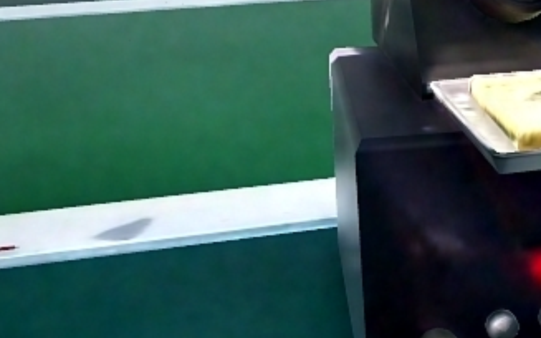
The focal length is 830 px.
depth to pixel x=485, y=173: 10 inches
pixel x=277, y=110/pixel x=204, y=219 farther from lens: pixel x=277, y=110
nearest to cam (pixel x=78, y=214|pixel x=525, y=4): pixel x=525, y=4
pixel x=288, y=159 z distance from camera: 21 inches
pixel x=455, y=272 camera depth: 11 inches
